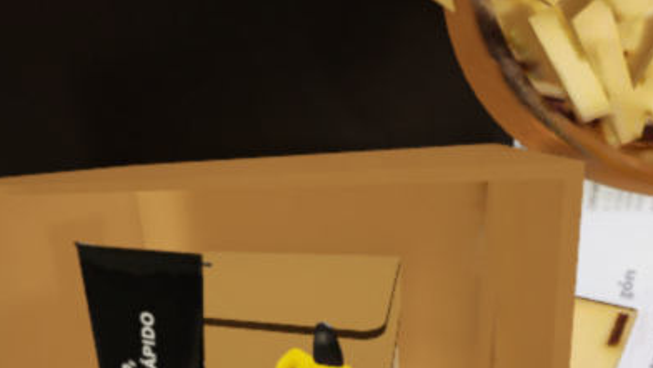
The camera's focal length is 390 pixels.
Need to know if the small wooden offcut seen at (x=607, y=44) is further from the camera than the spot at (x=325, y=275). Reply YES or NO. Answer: NO
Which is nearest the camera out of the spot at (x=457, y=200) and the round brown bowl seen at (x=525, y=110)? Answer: The round brown bowl seen at (x=525, y=110) sits closer.
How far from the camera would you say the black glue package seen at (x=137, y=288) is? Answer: Depth: 11.3 cm.
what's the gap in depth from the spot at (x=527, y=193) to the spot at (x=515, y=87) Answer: 3.1 cm, approximately.
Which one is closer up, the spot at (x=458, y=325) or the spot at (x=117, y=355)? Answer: The spot at (x=117, y=355), I think.
